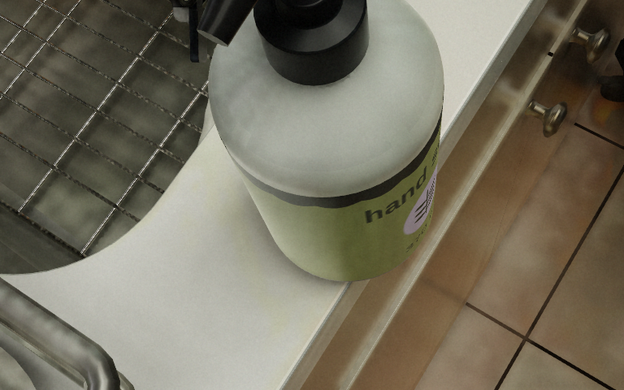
> From the camera, how far is the green soap pump bottle @ (x=303, y=108)? A rough figure will do.
21 cm
> Find the distance between the sink rack @ (x=2, y=54) and the camera. A rough figure will do.
65 cm
> Which is farther from the spot the photo was taken from, the spot at (x=21, y=97) or the spot at (x=595, y=140)?
the spot at (x=595, y=140)
> Checking: how far is the spot at (x=526, y=9) from my camera right now? A rough figure will do.
36 cm
> How far does the spot at (x=84, y=6) lie from the point of view of this shot? A rough figure will do.
69 cm
> Checking: how far is the spot at (x=307, y=188) from my camera right now? A rough figure will do.
22 cm
> Camera distance of the spot at (x=579, y=134)? A rough figure will do.
131 cm
